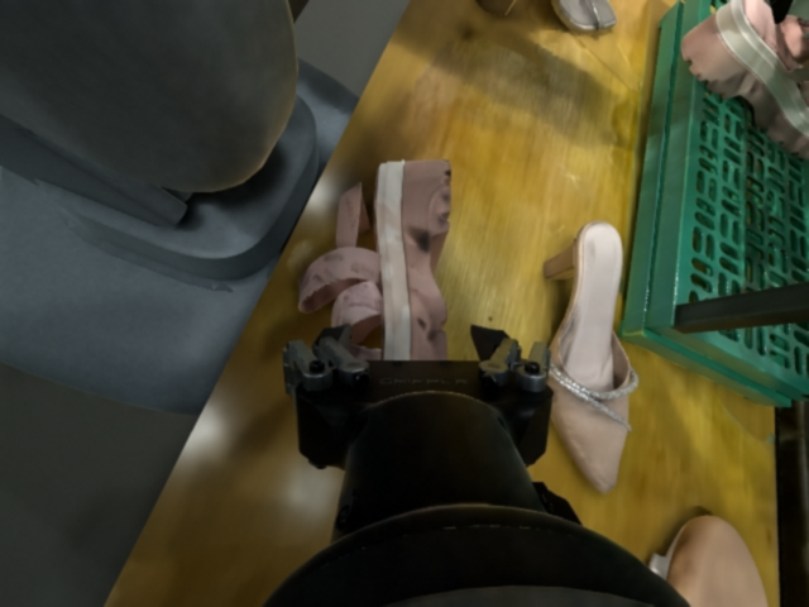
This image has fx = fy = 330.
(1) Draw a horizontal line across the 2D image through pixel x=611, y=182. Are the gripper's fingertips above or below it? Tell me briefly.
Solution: In the 2D image, the gripper's fingertips are below pixel x=611, y=182.
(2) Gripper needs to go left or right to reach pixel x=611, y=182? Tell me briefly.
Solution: Right, as far as I can tell.
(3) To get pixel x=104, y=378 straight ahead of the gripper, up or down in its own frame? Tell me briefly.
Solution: You'd move down.
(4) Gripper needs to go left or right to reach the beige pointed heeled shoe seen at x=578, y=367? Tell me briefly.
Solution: Right, as far as I can tell.
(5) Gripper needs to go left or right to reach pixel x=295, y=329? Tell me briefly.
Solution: Left, as far as I can tell.
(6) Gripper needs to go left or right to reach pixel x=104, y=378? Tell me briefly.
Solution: Left, as far as I can tell.
